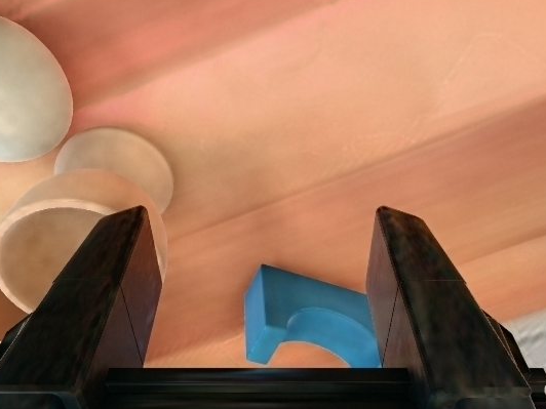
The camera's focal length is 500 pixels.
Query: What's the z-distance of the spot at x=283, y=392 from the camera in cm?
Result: 8.5 cm
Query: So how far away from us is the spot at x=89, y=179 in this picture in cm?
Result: 13.5 cm
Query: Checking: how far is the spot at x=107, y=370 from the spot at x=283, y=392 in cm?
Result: 3.0 cm
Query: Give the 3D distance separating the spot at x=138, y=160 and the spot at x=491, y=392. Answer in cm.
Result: 12.7 cm
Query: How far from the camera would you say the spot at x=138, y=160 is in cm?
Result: 16.5 cm
